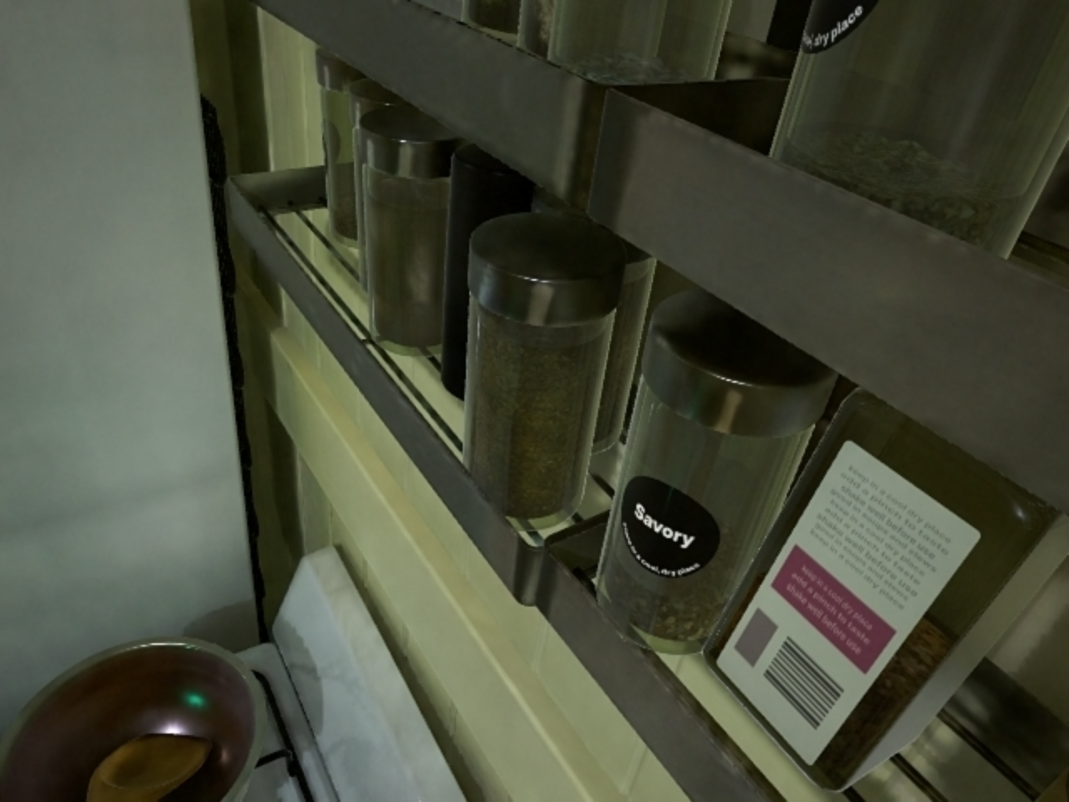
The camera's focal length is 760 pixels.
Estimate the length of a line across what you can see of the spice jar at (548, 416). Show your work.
Actual size ≈ 4.1 cm
Edge pixels: (464, 407), (595, 422)
Size in the image = √((595 - 464)² + (422 - 407)²) = 132 px
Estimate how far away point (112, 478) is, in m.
0.63
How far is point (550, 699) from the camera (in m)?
0.43
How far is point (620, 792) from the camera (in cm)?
39.3
